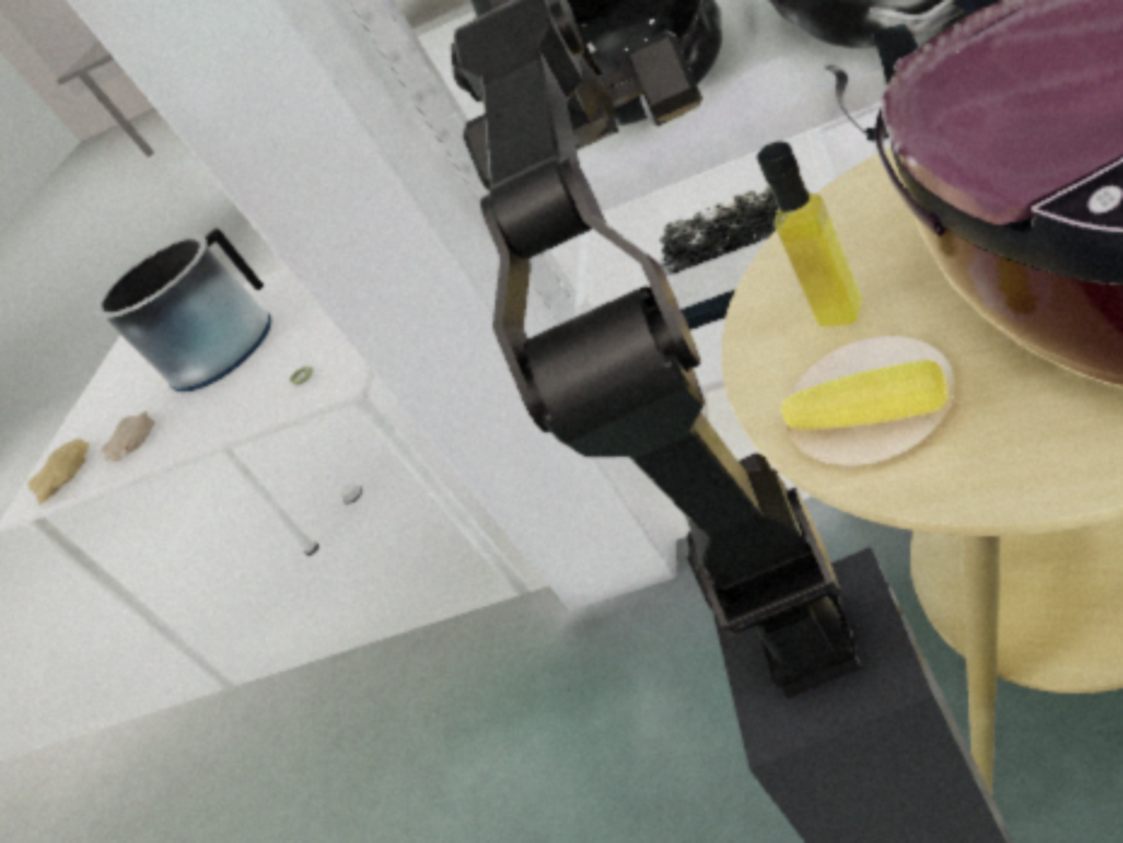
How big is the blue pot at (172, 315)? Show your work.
Actual span ≈ 27.5 cm
Edges: (144, 357), (242, 258)
Span in the image = √((242 − 144)² + (357 − 258)²) = 139 px
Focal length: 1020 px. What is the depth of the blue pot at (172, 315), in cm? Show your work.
Distance = focal length × actual span / span in the image = 1020 × 27.5 / 139 = 201.8 cm
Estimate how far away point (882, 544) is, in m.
1.711
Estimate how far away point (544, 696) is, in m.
1.759
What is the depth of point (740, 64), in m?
1.547
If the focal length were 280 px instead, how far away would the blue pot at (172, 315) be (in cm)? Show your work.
Distance = focal length × actual span / span in the image = 280 × 27.5 / 139 = 55.4 cm
